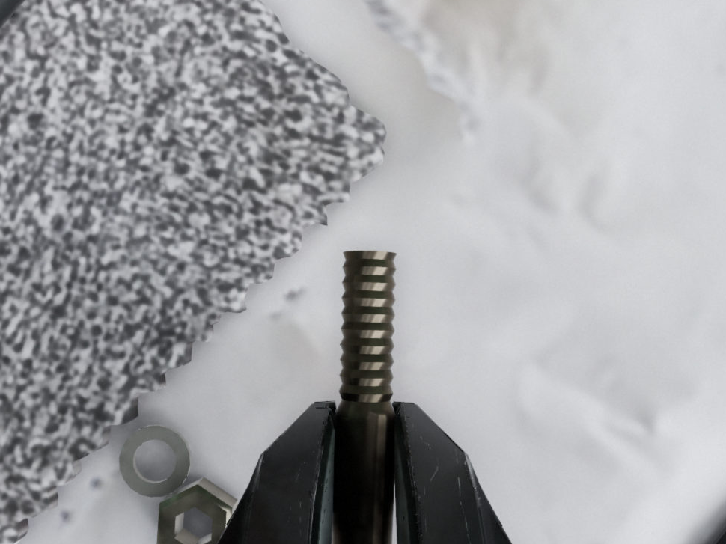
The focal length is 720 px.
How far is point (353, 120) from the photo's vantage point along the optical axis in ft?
0.434

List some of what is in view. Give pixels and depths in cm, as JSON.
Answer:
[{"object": "metal bolt", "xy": [361, 535], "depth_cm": 10.3}, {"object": "small washer", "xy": [136, 478], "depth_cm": 13.2}]

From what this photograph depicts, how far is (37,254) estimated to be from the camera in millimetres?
132

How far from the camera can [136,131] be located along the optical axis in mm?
133

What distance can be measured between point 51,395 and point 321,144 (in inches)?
2.66

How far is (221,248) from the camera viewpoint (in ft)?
0.431

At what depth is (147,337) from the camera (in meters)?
0.131

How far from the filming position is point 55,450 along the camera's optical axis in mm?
130

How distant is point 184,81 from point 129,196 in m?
0.024

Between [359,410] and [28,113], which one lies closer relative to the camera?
[359,410]

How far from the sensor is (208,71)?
0.133m

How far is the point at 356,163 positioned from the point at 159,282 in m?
0.042

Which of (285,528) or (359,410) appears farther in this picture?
(359,410)

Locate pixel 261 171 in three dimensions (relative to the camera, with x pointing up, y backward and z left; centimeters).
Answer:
(1.8, -13.2, 1.9)

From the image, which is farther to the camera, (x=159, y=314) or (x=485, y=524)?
(x=159, y=314)

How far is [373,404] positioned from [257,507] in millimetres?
28

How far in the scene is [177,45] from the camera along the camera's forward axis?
133mm

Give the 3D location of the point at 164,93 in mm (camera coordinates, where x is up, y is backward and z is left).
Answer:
(33, -133, 37)
